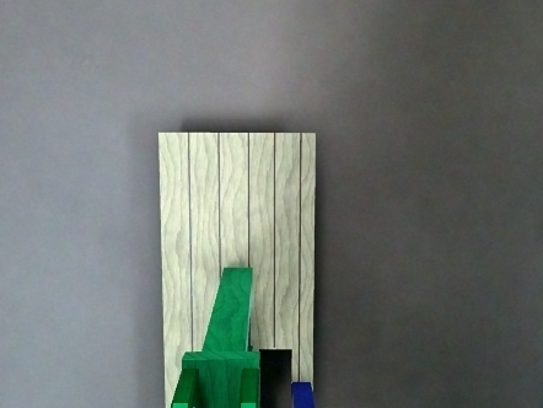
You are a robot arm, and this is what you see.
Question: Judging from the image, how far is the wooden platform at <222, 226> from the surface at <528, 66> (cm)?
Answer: 19.9 cm

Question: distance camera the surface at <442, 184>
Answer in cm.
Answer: 31.2 cm

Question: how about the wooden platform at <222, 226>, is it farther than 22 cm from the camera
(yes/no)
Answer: Yes

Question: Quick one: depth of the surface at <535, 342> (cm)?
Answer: 31.8 cm

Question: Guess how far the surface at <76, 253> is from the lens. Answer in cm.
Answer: 31.2 cm

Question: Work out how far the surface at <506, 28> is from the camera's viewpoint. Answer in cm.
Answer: 30.7 cm

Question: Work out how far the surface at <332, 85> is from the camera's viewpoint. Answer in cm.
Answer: 30.8 cm

